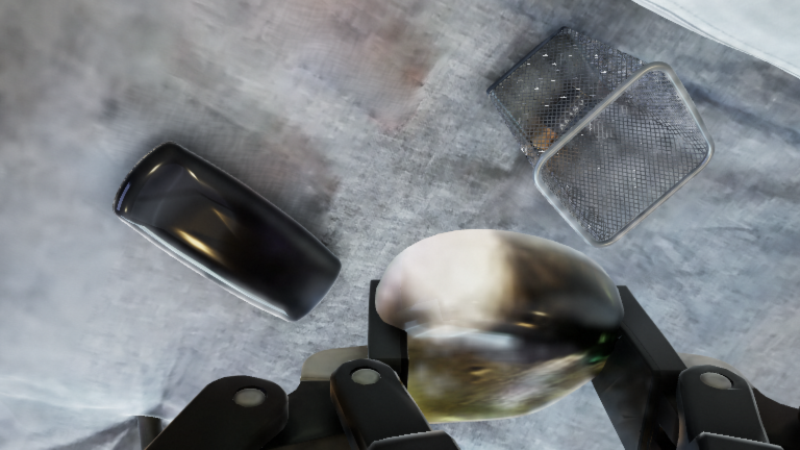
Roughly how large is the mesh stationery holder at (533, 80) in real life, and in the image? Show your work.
True size ≈ 13.3 cm
Edges: (536, 46), (665, 201)
Size in pixels = √((665 - 536)² + (201 - 46)²) = 202 px
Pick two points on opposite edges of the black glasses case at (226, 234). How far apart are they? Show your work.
True size ≈ 6.3 cm
Edges: (200, 274), (255, 191)
Size in pixels = √((255 - 200)² + (274 - 191)²) = 100 px
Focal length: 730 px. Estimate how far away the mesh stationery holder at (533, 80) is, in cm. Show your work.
Distance = focal length · true size / size in pixels = 730 · 13.3 / 202 = 48.1 cm
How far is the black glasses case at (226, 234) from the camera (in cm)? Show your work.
Distance = focal length · true size / size in pixels = 730 · 6.3 / 100 = 46.0 cm
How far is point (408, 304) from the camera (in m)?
0.14
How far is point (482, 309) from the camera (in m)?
0.13
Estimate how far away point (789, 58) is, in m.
0.37
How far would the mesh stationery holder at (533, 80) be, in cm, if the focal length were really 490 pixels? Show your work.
Distance = focal length · true size / size in pixels = 490 · 13.3 / 202 = 32.3 cm
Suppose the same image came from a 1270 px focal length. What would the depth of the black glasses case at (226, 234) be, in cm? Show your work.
Distance = focal length · true size / size in pixels = 1270 · 6.3 / 100 = 80.0 cm
